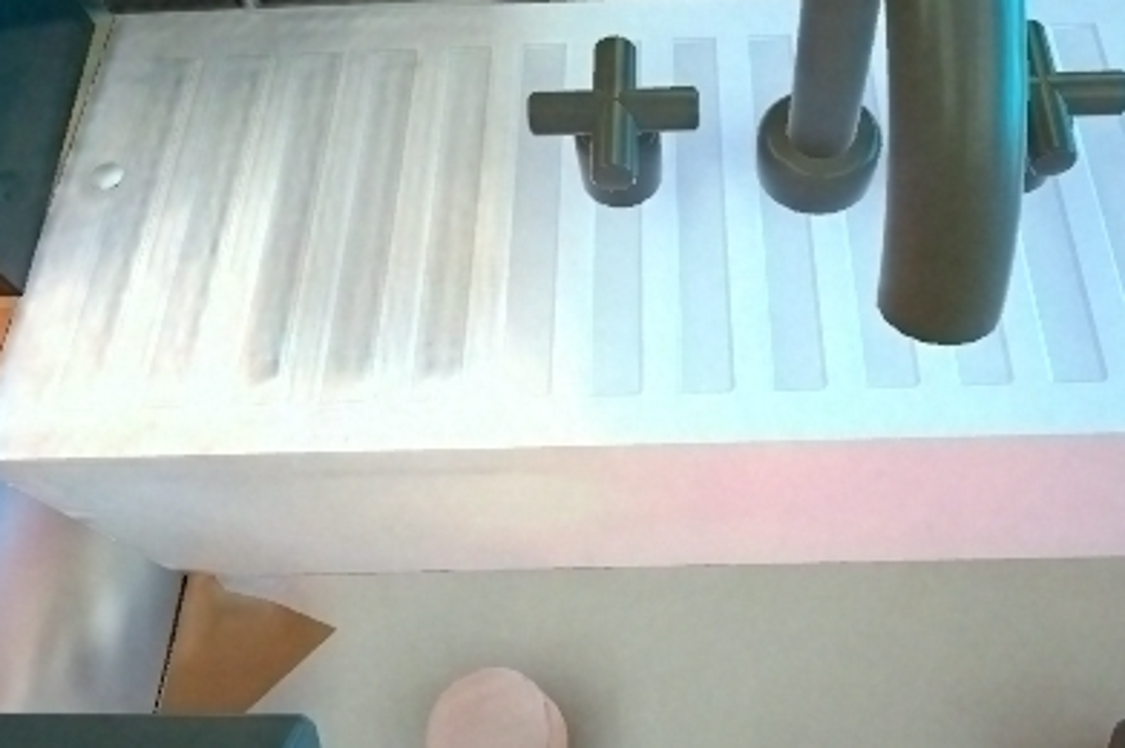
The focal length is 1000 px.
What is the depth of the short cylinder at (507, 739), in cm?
23.4
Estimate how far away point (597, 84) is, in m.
0.200
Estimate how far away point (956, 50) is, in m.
0.096
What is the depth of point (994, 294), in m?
0.105
